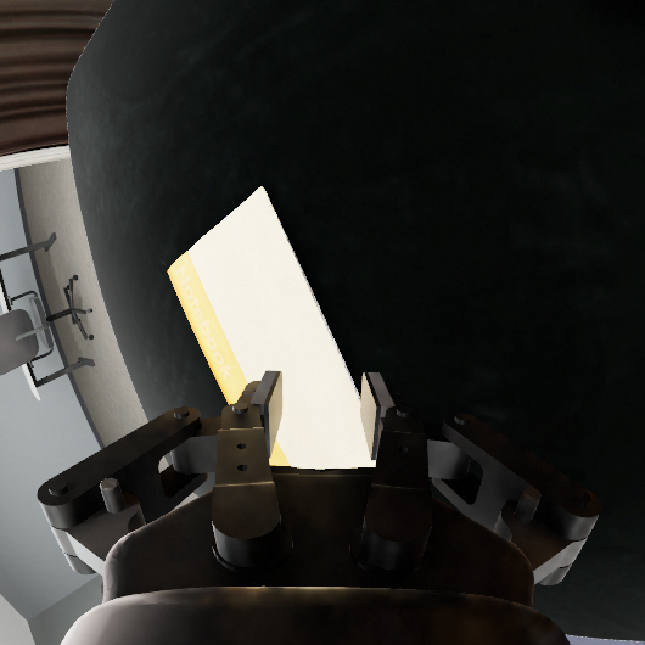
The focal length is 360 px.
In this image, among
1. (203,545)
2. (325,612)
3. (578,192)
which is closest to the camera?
(325,612)

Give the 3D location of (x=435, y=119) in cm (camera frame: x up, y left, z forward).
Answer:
(9.7, -5.5, 14.9)

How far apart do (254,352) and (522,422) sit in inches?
7.70

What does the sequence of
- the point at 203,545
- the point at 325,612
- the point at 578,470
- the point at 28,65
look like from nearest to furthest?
the point at 325,612, the point at 203,545, the point at 578,470, the point at 28,65

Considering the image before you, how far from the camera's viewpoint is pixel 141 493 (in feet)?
0.26

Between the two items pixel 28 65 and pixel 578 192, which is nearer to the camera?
pixel 578 192

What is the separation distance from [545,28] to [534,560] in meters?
0.19

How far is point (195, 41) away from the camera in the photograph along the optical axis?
0.21 m

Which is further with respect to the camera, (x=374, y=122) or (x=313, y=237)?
(x=313, y=237)

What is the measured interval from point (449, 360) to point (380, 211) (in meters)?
0.09

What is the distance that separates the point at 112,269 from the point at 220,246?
25.2 cm

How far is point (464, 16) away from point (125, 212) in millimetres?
367

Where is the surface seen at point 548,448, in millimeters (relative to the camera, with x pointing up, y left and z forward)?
(-69, -127, 166)

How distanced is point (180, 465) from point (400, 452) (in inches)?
2.73

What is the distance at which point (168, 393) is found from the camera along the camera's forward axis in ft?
1.40

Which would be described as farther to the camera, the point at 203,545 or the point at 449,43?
the point at 449,43

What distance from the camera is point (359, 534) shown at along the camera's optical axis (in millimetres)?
60

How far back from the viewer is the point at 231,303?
0.895 feet

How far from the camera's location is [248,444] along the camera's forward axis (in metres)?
0.08

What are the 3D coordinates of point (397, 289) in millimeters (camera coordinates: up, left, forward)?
(18, -41, 194)

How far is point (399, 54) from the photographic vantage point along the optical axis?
0.472 ft

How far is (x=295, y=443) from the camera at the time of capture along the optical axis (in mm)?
285

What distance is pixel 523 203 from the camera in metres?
0.14
